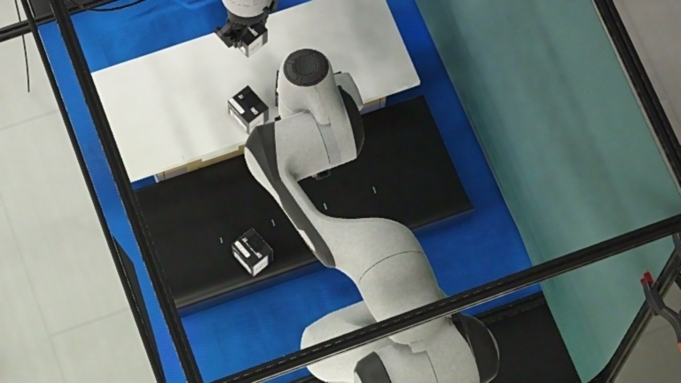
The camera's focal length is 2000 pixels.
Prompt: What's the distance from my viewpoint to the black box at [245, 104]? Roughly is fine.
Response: 3.5 metres

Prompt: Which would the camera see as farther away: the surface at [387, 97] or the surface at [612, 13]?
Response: The surface at [387, 97]

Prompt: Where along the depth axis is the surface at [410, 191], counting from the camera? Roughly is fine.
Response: 3.6 metres

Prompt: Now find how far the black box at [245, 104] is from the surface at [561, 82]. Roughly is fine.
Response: 0.6 metres

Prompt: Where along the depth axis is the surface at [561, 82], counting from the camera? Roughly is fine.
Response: 3.2 metres

